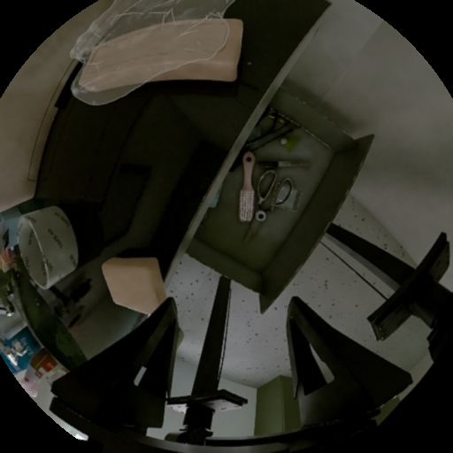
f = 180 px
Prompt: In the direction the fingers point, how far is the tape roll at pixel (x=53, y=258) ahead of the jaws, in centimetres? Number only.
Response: 1.6

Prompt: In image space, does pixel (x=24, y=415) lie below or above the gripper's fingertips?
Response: below

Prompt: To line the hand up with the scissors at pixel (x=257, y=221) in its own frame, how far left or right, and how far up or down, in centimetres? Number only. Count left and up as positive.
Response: (-6.7, -9.0)

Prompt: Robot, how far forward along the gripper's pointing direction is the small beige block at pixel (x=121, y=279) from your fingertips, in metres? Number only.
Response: 0.021

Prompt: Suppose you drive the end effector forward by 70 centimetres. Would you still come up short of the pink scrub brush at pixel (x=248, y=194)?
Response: no

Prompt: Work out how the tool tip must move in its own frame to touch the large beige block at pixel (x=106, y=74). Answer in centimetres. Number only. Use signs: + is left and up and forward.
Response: (8.9, 14.9, 5.0)

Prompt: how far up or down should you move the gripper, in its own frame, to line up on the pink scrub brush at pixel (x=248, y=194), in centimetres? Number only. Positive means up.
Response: -3.0

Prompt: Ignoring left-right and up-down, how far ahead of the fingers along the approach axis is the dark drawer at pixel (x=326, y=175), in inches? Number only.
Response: 12.4

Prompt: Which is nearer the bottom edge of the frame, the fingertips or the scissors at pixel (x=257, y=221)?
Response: the fingertips

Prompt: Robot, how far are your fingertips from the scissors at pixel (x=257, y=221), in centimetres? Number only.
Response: 32.3

